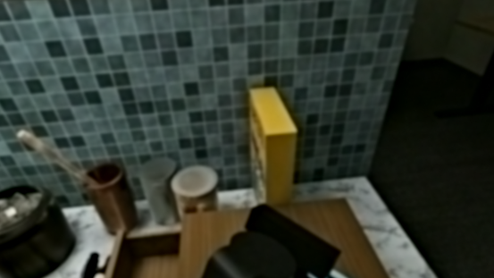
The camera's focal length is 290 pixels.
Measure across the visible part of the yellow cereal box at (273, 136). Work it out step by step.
Real size: about 25.3 cm
Edge pixels: (272, 87), (275, 204)
Size in the image = sqrt((275 - 272)^2 + (204 - 87)^2) = 117 px
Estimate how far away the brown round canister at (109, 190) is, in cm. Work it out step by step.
Real size: about 17.7 cm
Edge pixels: (97, 164), (130, 231)
Size in the image = sqrt((130 - 97)^2 + (231 - 164)^2) = 75 px
Distance from the camera = focal length * real size / size in the image = 290 * 17.7 / 75 = 68.4 cm
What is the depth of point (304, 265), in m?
0.268
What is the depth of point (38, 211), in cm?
58.7
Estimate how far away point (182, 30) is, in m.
0.574
